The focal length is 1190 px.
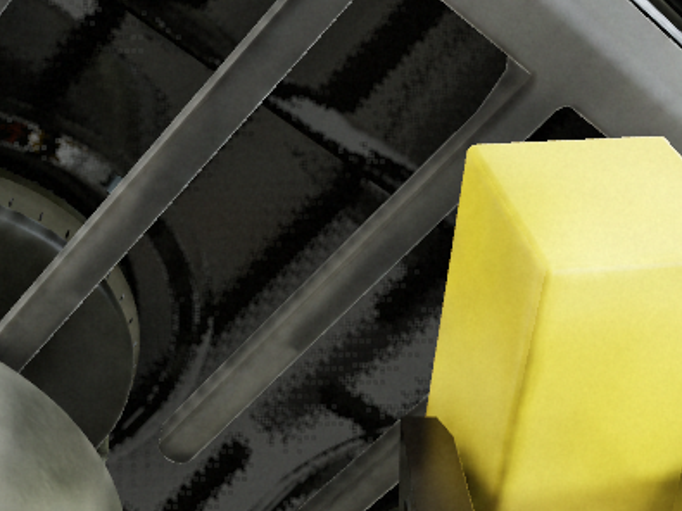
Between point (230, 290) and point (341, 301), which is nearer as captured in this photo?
point (341, 301)

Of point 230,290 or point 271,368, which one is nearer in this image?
point 271,368

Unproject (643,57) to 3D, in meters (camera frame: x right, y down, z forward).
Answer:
(0.064, -0.042, 0.252)

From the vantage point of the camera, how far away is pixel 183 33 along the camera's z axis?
281 mm

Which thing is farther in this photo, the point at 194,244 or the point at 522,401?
the point at 194,244

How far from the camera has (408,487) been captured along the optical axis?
0.15m

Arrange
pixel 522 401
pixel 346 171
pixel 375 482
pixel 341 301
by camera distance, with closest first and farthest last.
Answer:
pixel 522 401
pixel 341 301
pixel 375 482
pixel 346 171

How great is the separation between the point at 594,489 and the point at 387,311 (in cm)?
22.6

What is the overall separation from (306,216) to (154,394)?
3.09 inches

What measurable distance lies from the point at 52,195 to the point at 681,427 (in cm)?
22.2

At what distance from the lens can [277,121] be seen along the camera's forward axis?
328mm

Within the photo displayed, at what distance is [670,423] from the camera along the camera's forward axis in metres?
0.14

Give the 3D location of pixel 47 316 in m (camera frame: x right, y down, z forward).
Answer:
(-0.067, 0.014, 0.272)

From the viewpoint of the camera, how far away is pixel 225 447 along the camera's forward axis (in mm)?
397

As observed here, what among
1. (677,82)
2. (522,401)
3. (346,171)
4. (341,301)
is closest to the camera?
(522,401)

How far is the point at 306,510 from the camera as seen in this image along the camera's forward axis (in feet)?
1.08

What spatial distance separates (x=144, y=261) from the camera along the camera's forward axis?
13.53 inches

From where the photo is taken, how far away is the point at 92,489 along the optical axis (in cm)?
27.2

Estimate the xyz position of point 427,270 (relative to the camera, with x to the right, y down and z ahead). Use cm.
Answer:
(2.6, 0.4, 36.4)

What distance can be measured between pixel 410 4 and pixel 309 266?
10.2 centimetres

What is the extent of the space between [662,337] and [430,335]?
247 millimetres

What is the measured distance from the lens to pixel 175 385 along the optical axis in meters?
0.38

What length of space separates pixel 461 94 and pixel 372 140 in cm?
2.5
